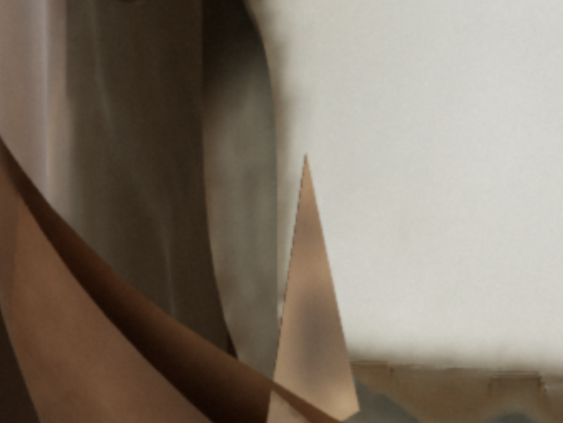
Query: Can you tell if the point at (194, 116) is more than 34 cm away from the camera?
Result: Yes.
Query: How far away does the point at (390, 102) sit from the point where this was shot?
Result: 53.5 cm.
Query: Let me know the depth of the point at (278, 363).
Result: 44.2 cm.
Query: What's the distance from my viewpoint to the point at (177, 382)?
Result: 45.1 cm.
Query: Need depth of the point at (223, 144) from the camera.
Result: 58.0 cm.
